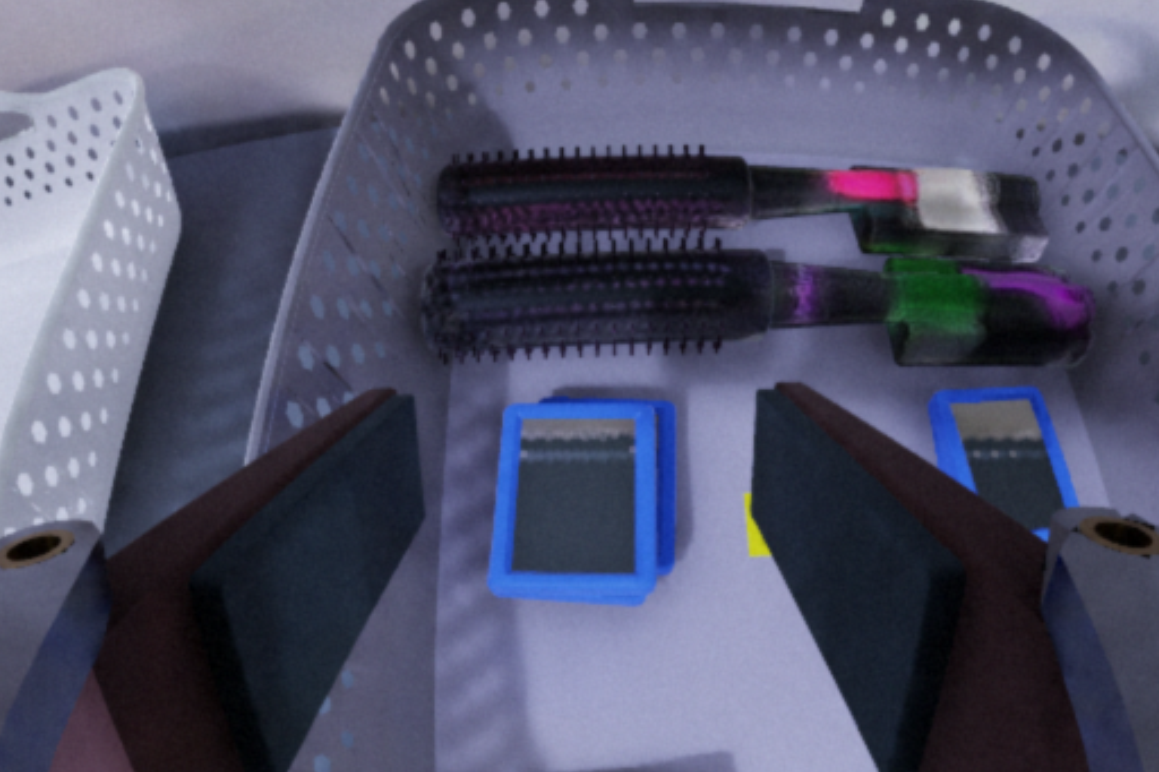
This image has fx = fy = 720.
Can I get the width of the small blue framed mirror at column 548, row 490 (inches)? Just the number. -> 1.6
Quick one: the small blue framed mirror at column 548, row 490 or the hair brush at column 614, row 198, which is farther out from the camera? -> hair brush
So how far is the small blue framed mirror at column 548, row 490 from the hair brush at column 614, row 198 (inches)? Just the number. -> 4.3
